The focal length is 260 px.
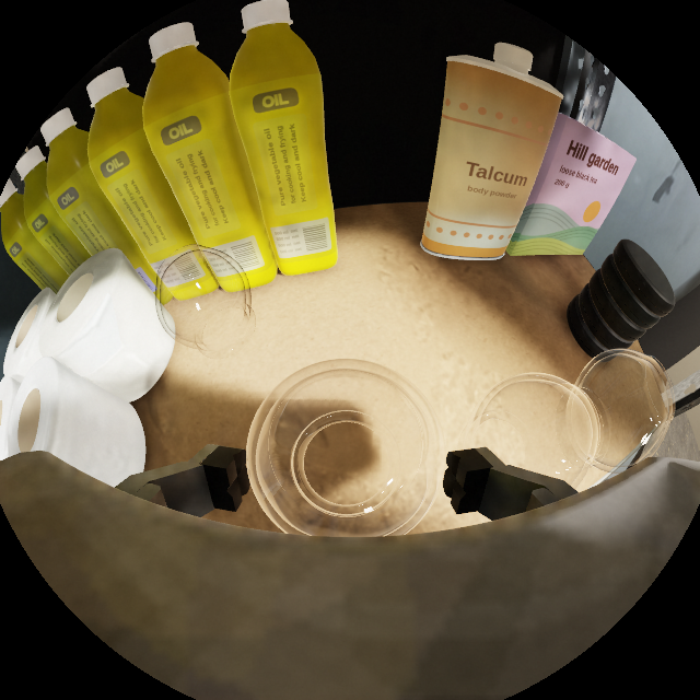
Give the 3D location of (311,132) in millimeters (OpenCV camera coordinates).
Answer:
(-25, -138, 126)

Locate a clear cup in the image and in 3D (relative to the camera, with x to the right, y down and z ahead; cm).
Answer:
(373, 424), at (0.6, 1.9, 6.6)

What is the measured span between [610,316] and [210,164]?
0.327 metres

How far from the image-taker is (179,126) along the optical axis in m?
0.092

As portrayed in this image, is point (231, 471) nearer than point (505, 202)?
Yes

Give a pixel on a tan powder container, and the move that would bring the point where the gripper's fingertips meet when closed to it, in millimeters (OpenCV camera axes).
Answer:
(481, 208), offset (118, -168, 102)

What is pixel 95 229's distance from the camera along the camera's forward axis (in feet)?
0.425

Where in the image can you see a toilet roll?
(120, 328)

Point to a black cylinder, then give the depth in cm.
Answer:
[586,304], 17.3 cm

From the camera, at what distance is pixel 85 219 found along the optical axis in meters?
0.117

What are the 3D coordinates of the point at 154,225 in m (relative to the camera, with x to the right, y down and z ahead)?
(-0.155, -0.098, 0.152)

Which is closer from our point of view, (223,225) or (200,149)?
(200,149)

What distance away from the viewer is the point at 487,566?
0.082 feet

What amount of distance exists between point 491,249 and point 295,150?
0.684ft

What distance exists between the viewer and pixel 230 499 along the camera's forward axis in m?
0.069

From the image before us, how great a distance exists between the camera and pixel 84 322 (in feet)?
0.358

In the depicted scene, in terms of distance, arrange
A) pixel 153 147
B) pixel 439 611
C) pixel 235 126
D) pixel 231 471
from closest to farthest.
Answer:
pixel 439 611 < pixel 231 471 < pixel 153 147 < pixel 235 126

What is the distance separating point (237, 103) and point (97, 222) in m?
0.149

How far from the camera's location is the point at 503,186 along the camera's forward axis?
0.166 meters

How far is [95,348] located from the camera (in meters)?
0.121

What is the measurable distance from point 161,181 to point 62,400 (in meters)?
0.162
